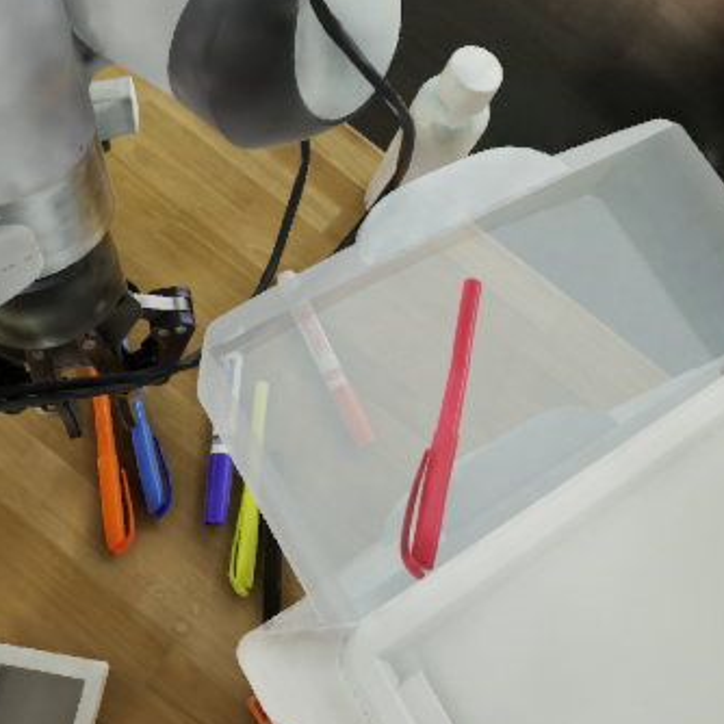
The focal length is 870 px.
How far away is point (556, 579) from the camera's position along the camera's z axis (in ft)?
0.98

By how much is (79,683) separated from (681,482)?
37.0 cm

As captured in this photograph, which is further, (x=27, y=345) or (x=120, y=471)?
(x=120, y=471)

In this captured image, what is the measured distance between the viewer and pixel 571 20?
181.6cm

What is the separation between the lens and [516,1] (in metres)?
1.79

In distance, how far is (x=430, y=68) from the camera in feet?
5.52

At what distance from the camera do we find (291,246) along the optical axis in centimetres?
64.6

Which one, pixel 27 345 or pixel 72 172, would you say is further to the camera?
pixel 27 345

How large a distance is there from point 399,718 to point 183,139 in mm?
494

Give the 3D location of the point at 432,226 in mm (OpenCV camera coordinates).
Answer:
(28, -54, 339)

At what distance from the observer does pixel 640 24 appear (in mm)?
1863

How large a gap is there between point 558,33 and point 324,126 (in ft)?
5.42

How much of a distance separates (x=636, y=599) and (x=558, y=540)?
3.4 centimetres

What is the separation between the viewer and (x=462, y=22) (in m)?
1.74

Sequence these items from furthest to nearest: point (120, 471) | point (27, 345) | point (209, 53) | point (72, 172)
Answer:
point (120, 471) > point (27, 345) > point (72, 172) > point (209, 53)

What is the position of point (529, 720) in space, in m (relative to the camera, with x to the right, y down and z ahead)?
(0.053, 0.111, 0.281)

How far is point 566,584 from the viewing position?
11.73 inches

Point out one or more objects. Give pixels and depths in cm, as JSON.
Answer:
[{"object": "pink marker", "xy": [469, 317], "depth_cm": 39.9}, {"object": "white square pen holder", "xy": [42, 707], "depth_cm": 51.0}, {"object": "white cap", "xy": [464, 96], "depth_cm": 51.3}]
